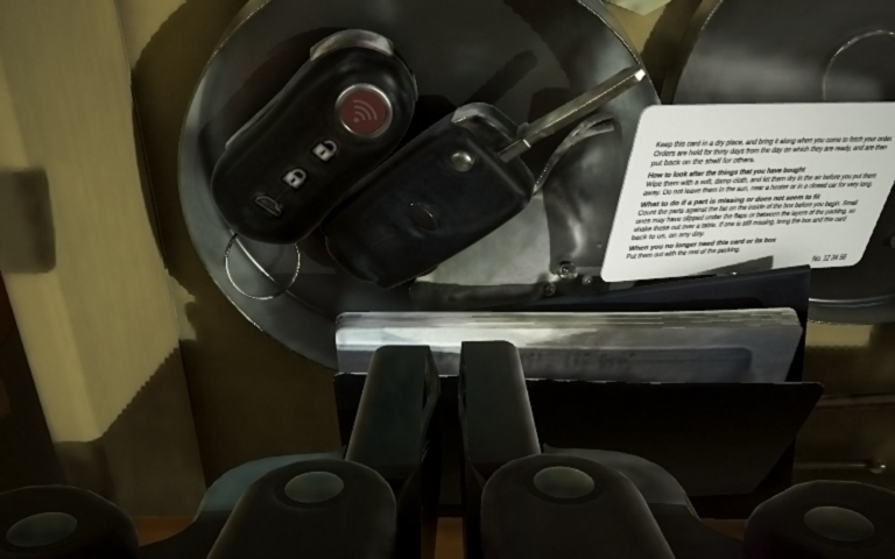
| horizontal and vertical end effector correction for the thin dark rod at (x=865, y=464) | right by 14.5 centimeters; down by 9.8 centimeters |
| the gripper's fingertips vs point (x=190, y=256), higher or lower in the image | lower |
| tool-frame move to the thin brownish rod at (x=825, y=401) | right by 12.5 centimeters; down by 7.1 centimeters; forward by 18.7 centimeters |
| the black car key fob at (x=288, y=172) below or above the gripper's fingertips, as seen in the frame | above |
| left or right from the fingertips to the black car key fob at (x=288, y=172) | left |
